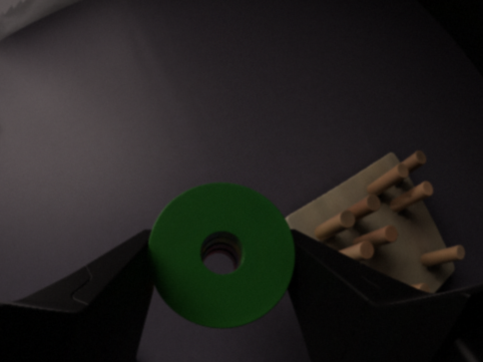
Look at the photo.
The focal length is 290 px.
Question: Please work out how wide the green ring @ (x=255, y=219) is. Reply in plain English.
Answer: To fit around the green ring @ (x=255, y=219), the fingers should spread 4.4 cm.

